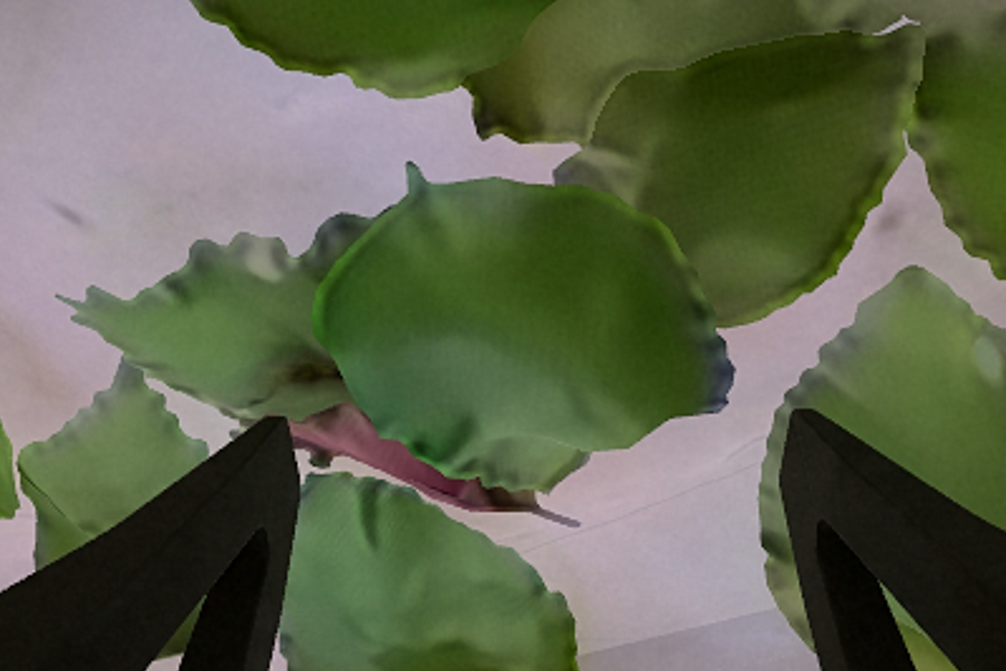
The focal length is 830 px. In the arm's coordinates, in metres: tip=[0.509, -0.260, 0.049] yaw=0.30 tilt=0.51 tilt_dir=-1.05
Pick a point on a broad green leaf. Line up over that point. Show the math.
Broad green leaf: at (497, 306)
Where the gripper would land: (526, 358)
Gap right in the picture ≈ -0.003 m
Gap up in the picture ≈ 0.007 m
Picture right, in the arm's axes = (cos(yaw), sin(yaw)) = (cos(0.30), sin(0.30)) = (0.955, 0.296)
Picture up, in the arm's axes = (-sin(yaw), cos(yaw)) = (-0.296, 0.955)
Move = gap right × picture right + gap up × picture up = -0.003 × (0.955, 0.296) + 0.007 × (-0.296, 0.955) = (-0.005, 0.006) m
Target = tip + move = (0.509, -0.260) + (-0.005, 0.006) = (0.504, -0.254) m
Length of the move = √((-0.005)² + 0.006²) = 0.008 m
Lined up before moving (within 0.02 m)? 0.008 < 0.02, so yes
